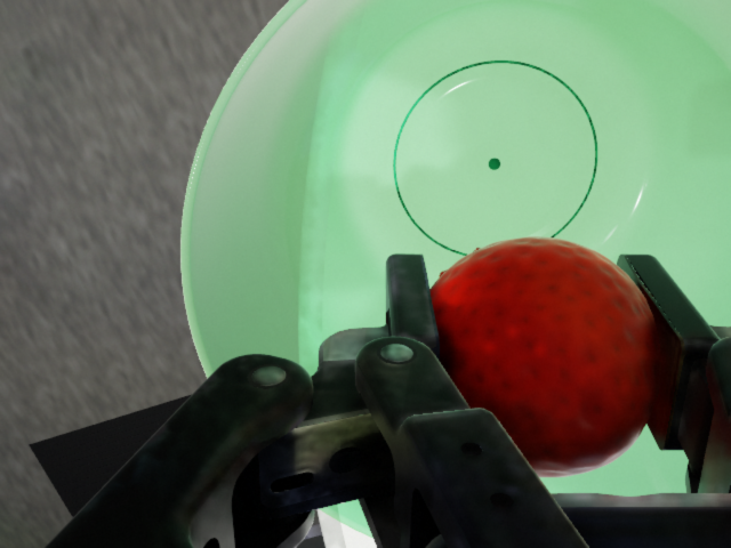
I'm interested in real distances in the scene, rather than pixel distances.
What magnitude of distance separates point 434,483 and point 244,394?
0.108ft

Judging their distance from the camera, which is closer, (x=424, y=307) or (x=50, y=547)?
(x=50, y=547)

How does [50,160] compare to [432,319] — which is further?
[50,160]

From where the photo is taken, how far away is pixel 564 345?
0.429 feet

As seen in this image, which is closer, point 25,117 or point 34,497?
point 25,117

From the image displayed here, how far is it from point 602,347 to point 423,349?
0.03 m

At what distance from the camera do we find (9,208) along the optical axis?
4.587 feet

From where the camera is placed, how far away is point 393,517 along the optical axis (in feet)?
0.42

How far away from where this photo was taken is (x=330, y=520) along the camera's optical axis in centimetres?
30.9

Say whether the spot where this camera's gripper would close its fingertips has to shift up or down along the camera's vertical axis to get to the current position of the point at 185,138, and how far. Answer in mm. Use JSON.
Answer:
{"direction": "up", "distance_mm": 215}

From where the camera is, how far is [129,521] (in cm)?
9.3

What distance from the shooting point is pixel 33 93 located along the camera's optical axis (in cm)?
131.8

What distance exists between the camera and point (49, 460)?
1609 millimetres

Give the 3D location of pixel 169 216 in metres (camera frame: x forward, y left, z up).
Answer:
(1.401, 0.318, 0.094)

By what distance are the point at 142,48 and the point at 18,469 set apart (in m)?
0.84

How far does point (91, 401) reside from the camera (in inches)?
61.16

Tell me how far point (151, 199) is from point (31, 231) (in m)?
0.21

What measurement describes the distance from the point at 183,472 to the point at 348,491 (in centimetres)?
3.3

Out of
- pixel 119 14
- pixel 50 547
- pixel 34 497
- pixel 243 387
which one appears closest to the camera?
pixel 50 547

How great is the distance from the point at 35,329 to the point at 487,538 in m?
1.52

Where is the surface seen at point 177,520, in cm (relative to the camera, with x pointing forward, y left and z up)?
(9.3, 2.0, -2.6)

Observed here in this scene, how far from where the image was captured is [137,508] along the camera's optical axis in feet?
0.31

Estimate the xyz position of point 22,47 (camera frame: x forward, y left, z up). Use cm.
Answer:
(128.9, 51.2, 33.8)

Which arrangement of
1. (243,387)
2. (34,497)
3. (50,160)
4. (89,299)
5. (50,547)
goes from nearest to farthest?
(50,547) → (243,387) → (50,160) → (89,299) → (34,497)

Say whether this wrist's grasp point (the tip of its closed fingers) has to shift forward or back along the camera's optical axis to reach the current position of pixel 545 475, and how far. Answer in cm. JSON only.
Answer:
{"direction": "back", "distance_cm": 3.4}

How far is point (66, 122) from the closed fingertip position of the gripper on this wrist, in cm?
128.6

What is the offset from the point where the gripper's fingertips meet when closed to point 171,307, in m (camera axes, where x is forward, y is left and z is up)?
(1.298, 0.360, -0.054)
